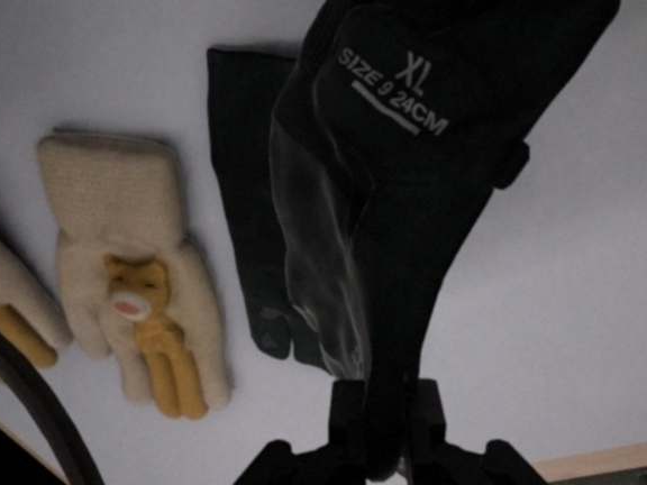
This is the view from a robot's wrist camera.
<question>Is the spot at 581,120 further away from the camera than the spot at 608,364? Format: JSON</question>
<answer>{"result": false}</answer>
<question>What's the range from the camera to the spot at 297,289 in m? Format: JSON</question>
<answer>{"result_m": 0.228}</answer>
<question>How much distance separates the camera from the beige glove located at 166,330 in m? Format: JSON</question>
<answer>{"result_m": 0.362}</answer>
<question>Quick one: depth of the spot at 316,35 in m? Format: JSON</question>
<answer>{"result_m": 0.177}</answer>
